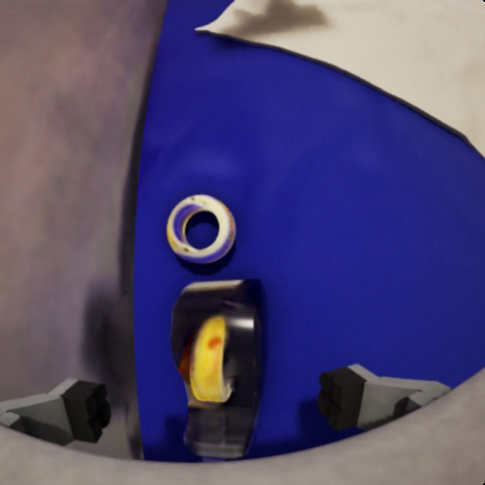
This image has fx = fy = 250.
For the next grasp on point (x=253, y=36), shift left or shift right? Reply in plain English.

The answer is right.

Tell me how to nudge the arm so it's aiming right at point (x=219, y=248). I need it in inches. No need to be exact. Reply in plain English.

Roughly 0 in right and 2 in up.

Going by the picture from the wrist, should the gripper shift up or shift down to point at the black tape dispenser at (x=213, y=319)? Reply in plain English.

The gripper should go up.

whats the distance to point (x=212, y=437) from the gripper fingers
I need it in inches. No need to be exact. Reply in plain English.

2 in from the fingertips.

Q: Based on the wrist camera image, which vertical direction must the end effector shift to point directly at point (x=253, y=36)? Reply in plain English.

Go up.

